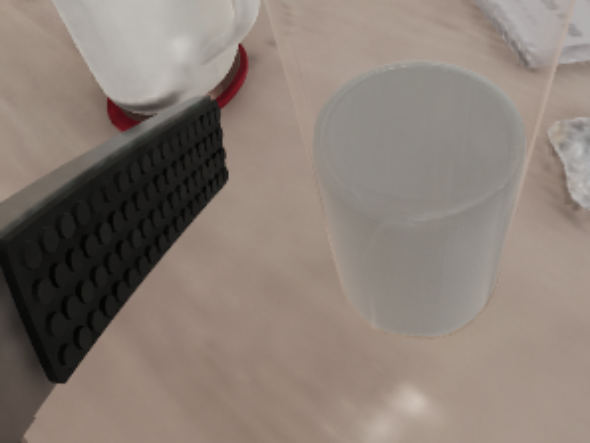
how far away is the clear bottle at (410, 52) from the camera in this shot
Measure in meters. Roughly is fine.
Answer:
0.07 m
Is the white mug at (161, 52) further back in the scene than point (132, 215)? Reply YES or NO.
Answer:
YES
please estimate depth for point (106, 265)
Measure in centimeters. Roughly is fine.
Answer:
7 cm
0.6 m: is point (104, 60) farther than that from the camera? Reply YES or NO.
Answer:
NO
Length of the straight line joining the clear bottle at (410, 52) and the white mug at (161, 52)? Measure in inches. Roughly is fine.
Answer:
7 in
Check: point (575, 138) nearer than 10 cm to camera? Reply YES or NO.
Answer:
NO
